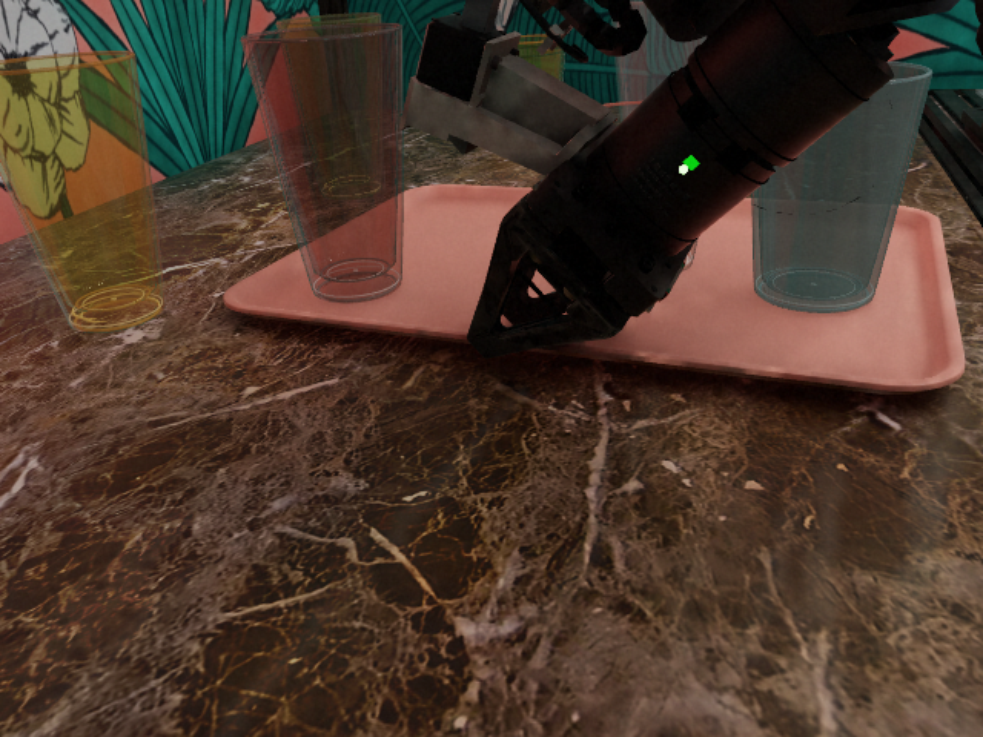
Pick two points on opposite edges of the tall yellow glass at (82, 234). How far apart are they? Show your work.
Physical size ≈ 15.5 cm
Opposite edges: (60, 53), (95, 333)
Size in the image = sqrt((95 - 60)^2 + (333 - 53)^2) = 282 px
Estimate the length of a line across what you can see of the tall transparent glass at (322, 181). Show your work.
Physical size ≈ 15.5 cm
Opposite edges: (322, 24), (322, 300)
Size in the image = 300 - 24 = 276 px
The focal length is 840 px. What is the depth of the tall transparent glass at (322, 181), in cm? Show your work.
Distance from the camera = focal length * physical size / size in the image = 840 * 15.5 / 276 = 47.2 cm
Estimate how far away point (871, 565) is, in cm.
26.1
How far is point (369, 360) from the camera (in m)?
0.417
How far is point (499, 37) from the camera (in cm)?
35.1
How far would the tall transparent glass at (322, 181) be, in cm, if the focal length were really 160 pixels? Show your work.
Distance from the camera = focal length * physical size / size in the image = 160 * 15.5 / 276 = 9.0 cm
